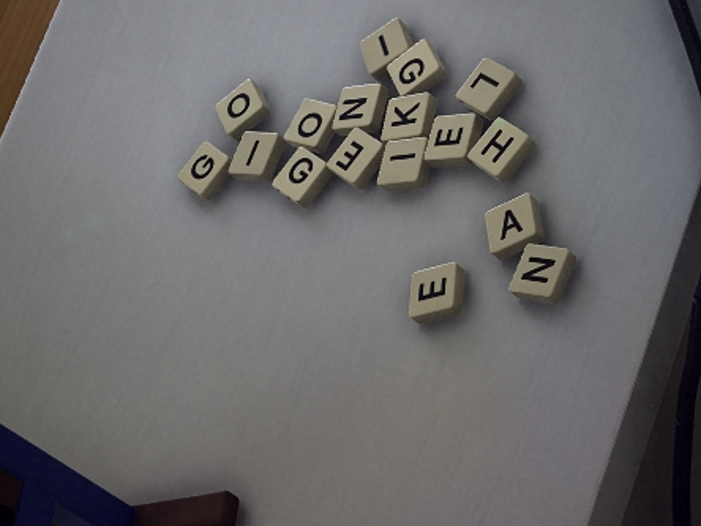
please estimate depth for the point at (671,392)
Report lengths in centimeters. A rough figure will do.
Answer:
85 centimeters
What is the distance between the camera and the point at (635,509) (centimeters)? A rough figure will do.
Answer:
84 centimeters
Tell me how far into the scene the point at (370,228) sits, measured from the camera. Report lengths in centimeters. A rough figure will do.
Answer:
93 centimeters
